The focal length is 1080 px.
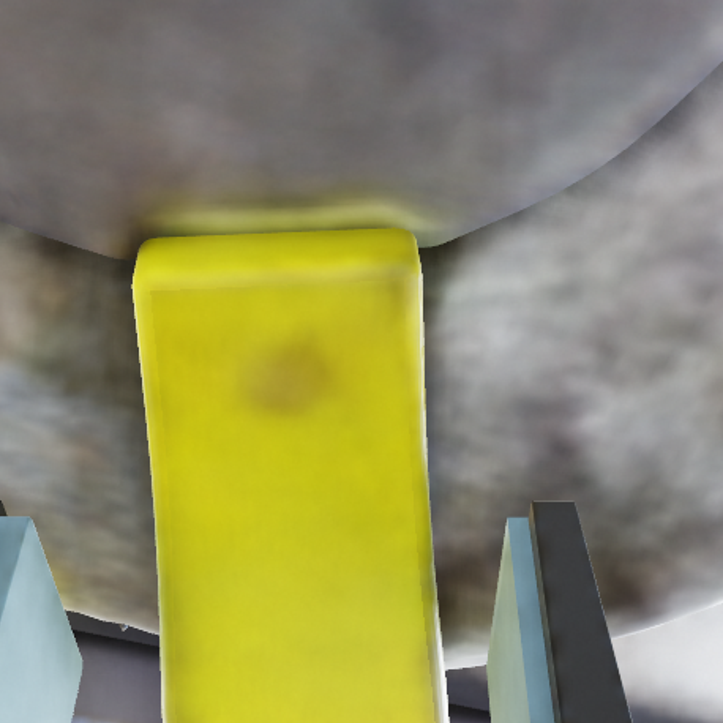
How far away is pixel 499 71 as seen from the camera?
0.089 metres

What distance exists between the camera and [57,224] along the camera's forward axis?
94 mm

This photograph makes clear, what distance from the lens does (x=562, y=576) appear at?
9.8cm

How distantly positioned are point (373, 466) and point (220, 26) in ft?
0.140

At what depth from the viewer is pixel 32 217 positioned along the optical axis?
9.4cm

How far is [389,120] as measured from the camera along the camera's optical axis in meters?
0.091

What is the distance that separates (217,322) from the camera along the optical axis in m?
0.093

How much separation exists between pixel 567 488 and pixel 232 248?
0.055 metres

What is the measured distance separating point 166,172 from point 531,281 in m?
0.039

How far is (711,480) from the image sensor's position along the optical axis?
0.128 meters

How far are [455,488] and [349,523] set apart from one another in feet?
0.079

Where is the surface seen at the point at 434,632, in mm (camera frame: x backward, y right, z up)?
(-117, 8, -29)

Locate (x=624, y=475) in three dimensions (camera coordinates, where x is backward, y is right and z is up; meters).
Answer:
(-0.126, 0.031, -0.013)

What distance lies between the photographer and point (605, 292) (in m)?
0.111

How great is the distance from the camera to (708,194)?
0.103m

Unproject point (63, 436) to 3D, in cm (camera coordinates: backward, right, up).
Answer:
(-12.3, -3.4, -0.8)
